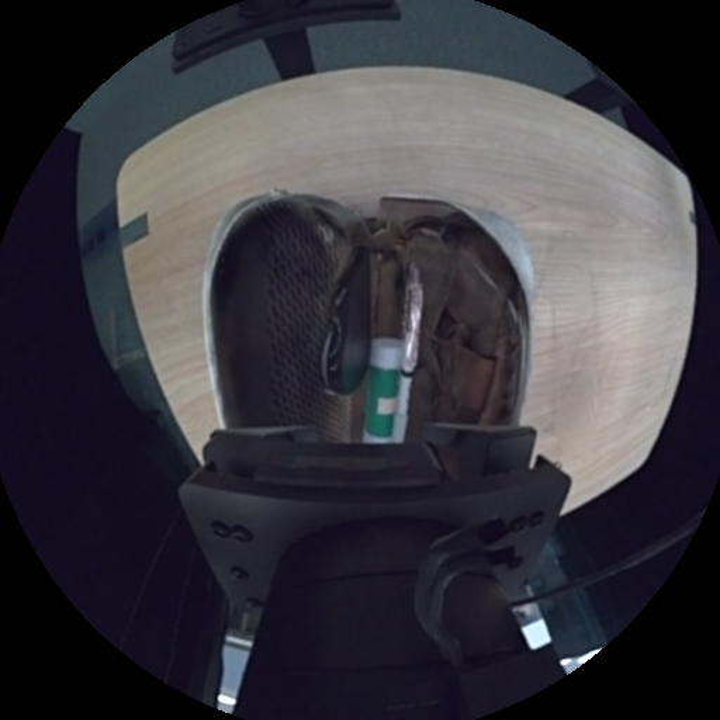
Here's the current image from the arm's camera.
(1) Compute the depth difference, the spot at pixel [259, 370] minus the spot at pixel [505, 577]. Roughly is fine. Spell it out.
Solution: five centimetres
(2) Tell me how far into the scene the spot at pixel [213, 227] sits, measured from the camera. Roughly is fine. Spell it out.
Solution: fifteen centimetres
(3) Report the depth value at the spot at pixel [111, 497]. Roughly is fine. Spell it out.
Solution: fifty-six centimetres
